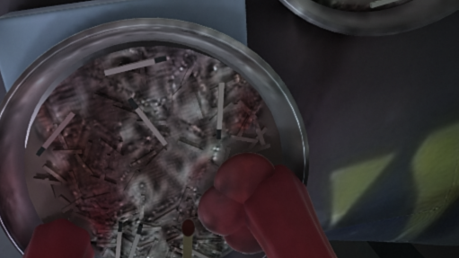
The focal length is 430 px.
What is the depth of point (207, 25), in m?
0.19
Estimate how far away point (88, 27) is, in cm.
18.4
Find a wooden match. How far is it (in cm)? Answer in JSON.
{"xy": [187, 230], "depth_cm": 9.1}
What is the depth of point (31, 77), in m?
0.17
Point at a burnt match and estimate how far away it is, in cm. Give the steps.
Position in the image: (219, 110)
Edges: (218, 139), (221, 81)
Size in the image = √((221 − 218)² + (139 − 81)²) = 58 px
True size ≈ 2.6 cm
Depth = focal length × true size / size in the image = 430 × 2.6 / 58 = 19.3 cm
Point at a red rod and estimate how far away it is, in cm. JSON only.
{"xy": [66, 245], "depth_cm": 19.2}
